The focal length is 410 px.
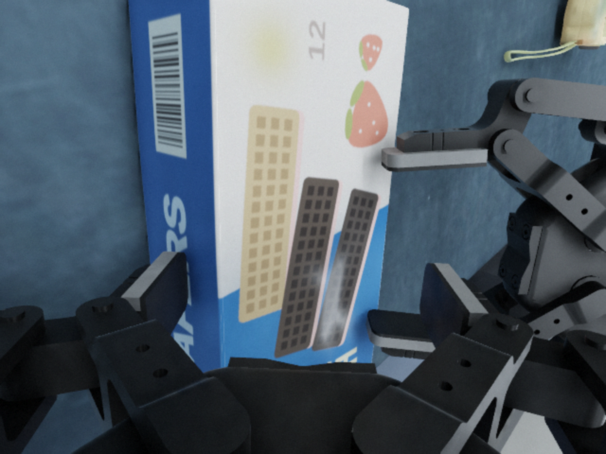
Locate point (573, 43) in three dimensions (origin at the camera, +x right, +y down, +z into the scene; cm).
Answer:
(27.4, -18.6, 41.8)

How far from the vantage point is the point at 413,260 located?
0.34 meters

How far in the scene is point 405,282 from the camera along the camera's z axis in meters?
0.34

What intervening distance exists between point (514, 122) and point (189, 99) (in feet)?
0.39

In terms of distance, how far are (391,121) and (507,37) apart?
25.1 centimetres

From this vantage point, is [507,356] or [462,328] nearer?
[507,356]

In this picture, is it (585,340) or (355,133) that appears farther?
(355,133)

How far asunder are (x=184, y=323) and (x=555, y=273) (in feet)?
0.50

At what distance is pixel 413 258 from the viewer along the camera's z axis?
1.098 feet

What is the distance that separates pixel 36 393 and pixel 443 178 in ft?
1.01

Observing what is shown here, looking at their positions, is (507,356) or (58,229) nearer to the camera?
(507,356)

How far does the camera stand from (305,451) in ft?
0.21

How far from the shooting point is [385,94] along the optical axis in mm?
172

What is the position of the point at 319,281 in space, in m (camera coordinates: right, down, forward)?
(0.007, 0.023, 0.171)

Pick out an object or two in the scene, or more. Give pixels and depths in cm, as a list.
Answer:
- yellow tape measure (579, 29): 40.8 cm

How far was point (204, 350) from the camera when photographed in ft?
0.50

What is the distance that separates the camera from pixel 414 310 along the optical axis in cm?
35.9

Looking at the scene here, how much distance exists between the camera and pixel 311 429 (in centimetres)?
6.9
